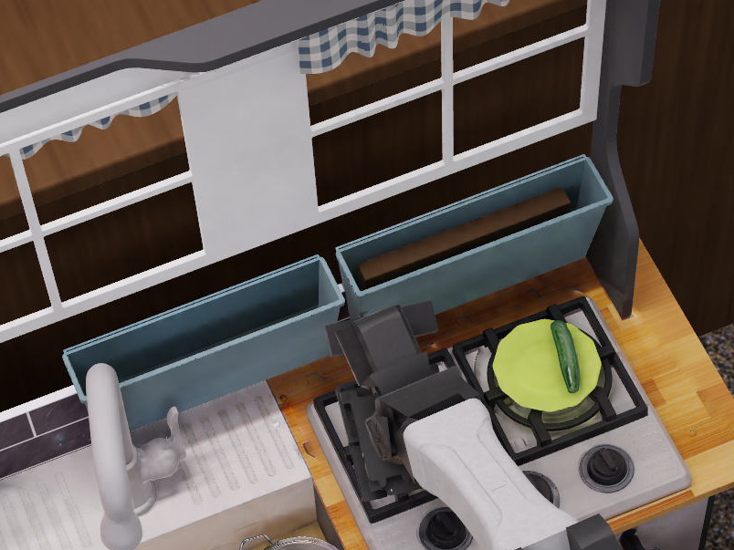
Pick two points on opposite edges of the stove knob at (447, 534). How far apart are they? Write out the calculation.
Actual size ≈ 3.4 cm
Endpoints: (433, 516), (457, 546)
Apparent size = √((457 - 433)² + (546 - 516)²) = 38 px
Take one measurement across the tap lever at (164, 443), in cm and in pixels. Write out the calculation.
Actual size ≈ 3.8 cm
Endpoints: (140, 448), (181, 440)
Apparent size = √((181 - 140)² + (448 - 440)²) = 42 px
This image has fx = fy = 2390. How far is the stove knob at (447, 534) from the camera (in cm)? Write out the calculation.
Distance from the camera = focal length × actual size / apparent size = 2390 × 3.4 / 38 = 213.8 cm
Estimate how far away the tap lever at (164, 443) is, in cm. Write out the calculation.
Distance from the camera = focal length × actual size / apparent size = 2390 × 3.8 / 42 = 216.2 cm
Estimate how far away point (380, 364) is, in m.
1.867
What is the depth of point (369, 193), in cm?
205.2
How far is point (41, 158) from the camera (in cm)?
210.2
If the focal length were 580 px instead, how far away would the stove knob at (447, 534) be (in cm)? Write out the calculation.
Distance from the camera = focal length × actual size / apparent size = 580 × 3.4 / 38 = 51.9 cm
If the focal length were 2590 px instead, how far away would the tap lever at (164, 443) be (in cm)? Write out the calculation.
Distance from the camera = focal length × actual size / apparent size = 2590 × 3.8 / 42 = 234.3 cm
